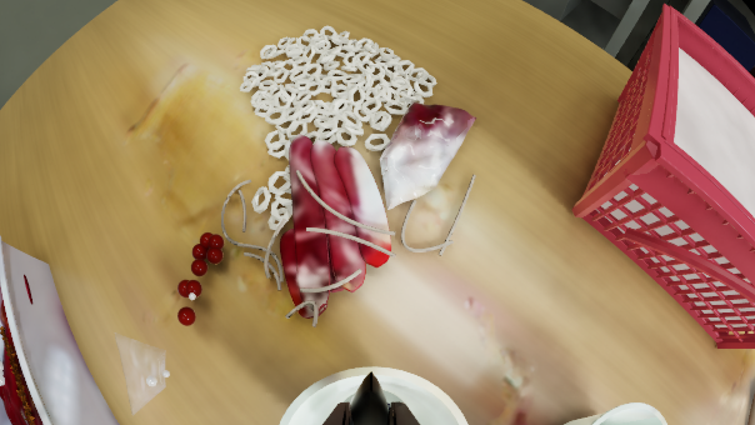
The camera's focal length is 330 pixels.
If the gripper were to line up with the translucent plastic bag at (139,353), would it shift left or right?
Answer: left
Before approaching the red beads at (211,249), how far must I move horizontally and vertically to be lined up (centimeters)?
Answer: left: 9.4cm and up: 2.0cm
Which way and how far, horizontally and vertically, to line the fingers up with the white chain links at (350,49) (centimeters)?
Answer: left: 1.6cm and up: 16.9cm
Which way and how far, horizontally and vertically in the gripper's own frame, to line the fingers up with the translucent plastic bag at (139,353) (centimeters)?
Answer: left: 15.0cm and down: 4.3cm
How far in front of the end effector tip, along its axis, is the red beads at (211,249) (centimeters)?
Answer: roughly 10.6cm
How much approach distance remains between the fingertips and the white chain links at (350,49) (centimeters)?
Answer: roughly 22.3cm
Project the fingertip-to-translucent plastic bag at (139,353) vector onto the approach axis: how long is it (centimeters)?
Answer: roughly 7.9cm
